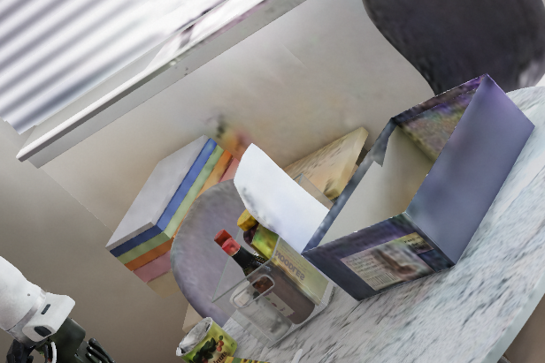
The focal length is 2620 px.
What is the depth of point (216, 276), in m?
4.833
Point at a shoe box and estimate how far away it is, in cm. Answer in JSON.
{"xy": [404, 185], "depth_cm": 420.9}
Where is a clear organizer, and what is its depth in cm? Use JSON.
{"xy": [299, 300], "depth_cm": 419.1}
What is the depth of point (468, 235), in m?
3.928
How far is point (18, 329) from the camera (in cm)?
410.1
